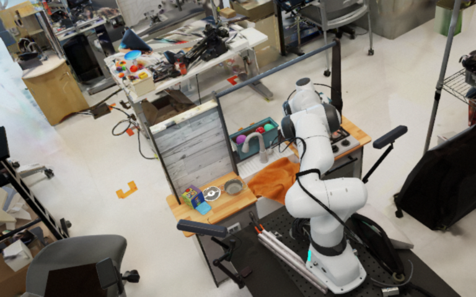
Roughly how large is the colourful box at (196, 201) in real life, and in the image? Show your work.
Actual span ≈ 15.6 cm
Endpoints: (185, 189), (207, 212)
Span in pixels = √((207 − 185)² + (212 − 189)²) = 32 px
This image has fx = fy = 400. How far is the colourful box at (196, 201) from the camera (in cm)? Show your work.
Depth = focal length × actual span / span in pixels = 400 × 15.6 / 32 = 195.0 cm
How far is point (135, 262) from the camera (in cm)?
253.4
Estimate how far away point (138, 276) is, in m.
2.026
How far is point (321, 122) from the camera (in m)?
1.352
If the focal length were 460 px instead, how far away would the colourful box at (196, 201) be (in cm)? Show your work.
Depth = focal length × actual span / span in pixels = 460 × 15.6 / 32 = 224.2 cm
